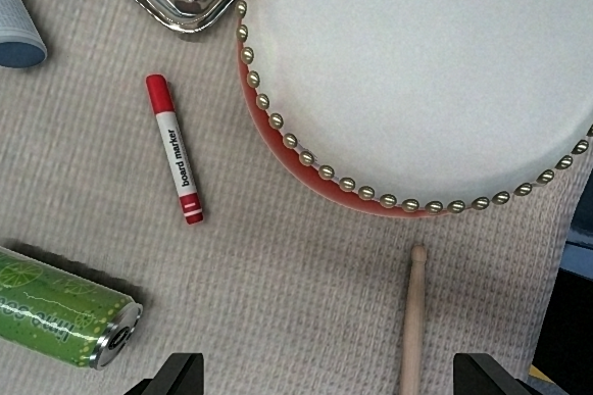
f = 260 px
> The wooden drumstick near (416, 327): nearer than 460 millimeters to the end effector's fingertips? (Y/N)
Y
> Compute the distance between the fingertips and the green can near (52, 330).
approximately 245 millimeters
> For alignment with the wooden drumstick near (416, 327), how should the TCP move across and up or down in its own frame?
100 millimeters right, 87 millimeters down
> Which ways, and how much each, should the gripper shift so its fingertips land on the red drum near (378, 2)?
32 millimeters right, 142 millimeters up, 64 millimeters forward
